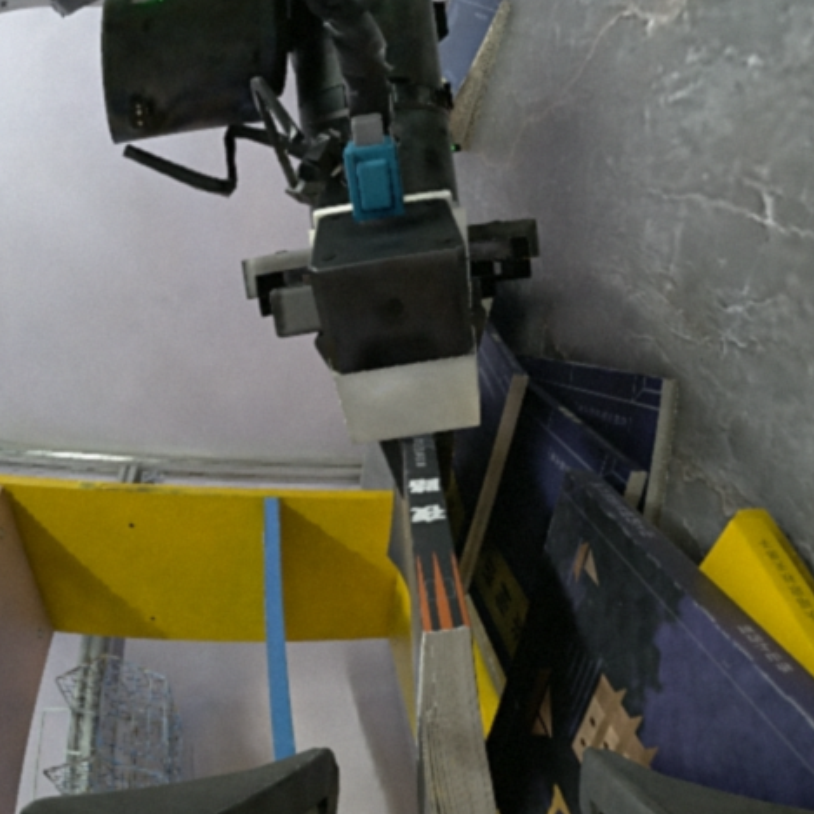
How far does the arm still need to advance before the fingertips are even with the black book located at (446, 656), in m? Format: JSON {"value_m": 0.020}
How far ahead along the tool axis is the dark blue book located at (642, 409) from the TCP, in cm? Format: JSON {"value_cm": 9.4}
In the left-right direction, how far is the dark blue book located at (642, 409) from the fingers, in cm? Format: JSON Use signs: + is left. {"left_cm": -6.5}
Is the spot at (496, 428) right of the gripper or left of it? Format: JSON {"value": "right"}
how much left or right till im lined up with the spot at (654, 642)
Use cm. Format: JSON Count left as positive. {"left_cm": -4.8}
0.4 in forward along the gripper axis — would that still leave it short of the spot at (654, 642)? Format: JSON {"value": true}
